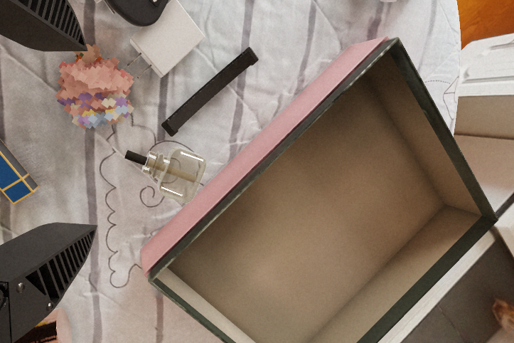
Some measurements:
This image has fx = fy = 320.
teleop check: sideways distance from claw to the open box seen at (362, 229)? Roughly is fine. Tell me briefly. My estimate is 22 centimeters right.
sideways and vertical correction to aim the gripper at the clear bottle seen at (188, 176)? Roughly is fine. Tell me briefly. Slide 4 centimeters right and 3 centimeters down.
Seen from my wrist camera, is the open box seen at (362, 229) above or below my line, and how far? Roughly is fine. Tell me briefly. Looks like 10 centimeters down.
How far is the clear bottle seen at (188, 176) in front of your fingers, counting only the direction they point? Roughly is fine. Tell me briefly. 10 centimeters or so.
